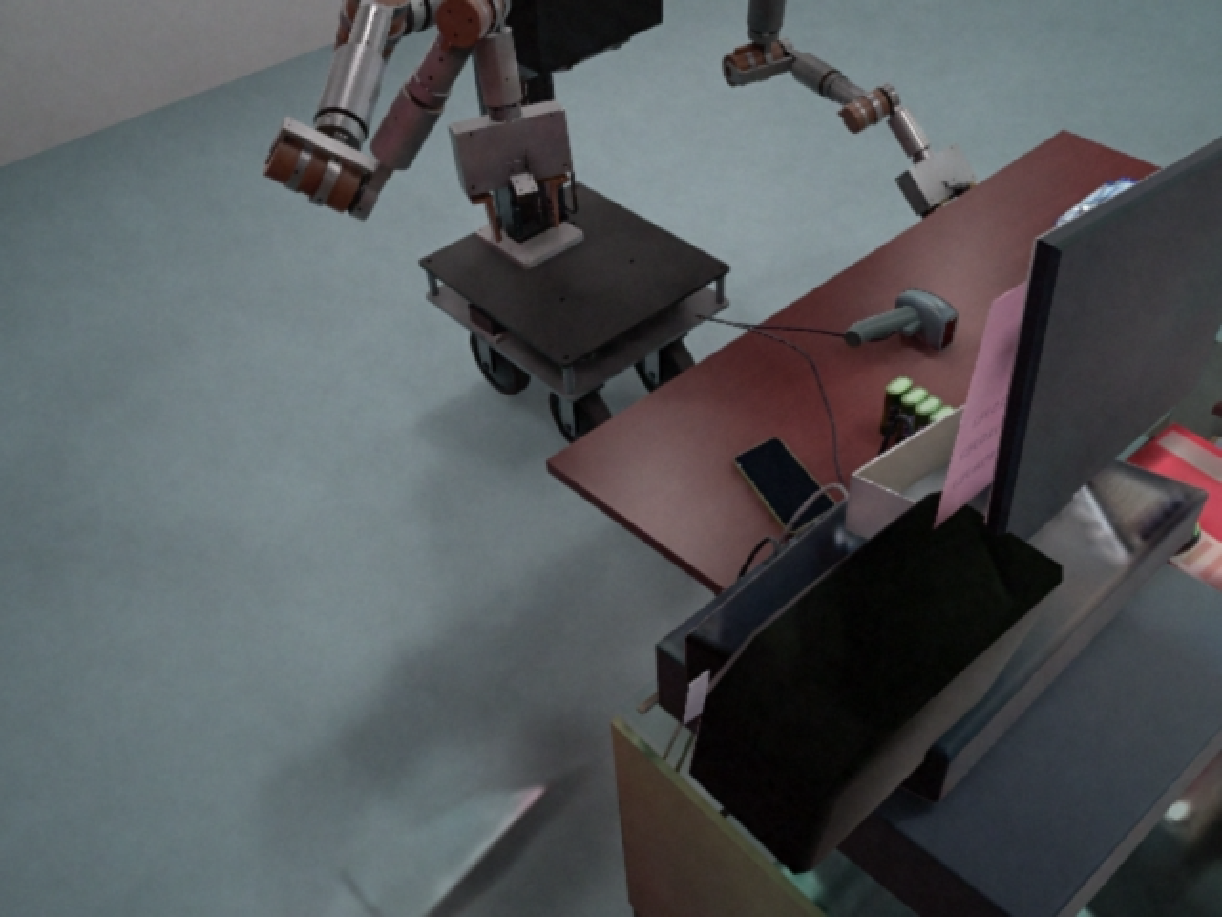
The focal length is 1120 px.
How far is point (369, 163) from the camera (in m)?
1.457
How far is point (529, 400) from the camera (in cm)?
273.7
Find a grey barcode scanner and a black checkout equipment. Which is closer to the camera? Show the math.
Grey barcode scanner: pixel (940, 331), depth ~ 158.1 cm
Black checkout equipment: pixel (877, 663), depth ~ 82.0 cm
Compare the depths: 82.0 < 158.1
Closer: black checkout equipment
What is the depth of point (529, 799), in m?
1.969
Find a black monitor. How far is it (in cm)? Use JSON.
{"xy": [1062, 407], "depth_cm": 84.3}
